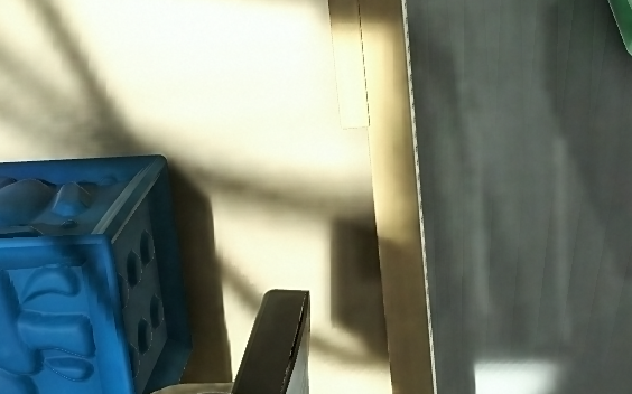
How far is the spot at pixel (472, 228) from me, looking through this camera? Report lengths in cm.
The spot at pixel (472, 228) lies at roughly 25.5 centimeters from the camera.

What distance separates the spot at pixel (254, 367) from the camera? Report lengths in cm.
From the viewpoint of this photo, the spot at pixel (254, 367) is 13.0 centimeters away.

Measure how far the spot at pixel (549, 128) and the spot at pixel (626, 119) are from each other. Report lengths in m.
As the crow flies, the spot at pixel (549, 128) to the spot at pixel (626, 119) is 0.018 meters.

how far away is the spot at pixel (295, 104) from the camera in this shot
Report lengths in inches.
From where the picture was taken, the spot at pixel (295, 104) is about 9.5 inches away.

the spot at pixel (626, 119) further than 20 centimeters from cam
yes

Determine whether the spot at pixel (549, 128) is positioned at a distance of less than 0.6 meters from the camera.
yes

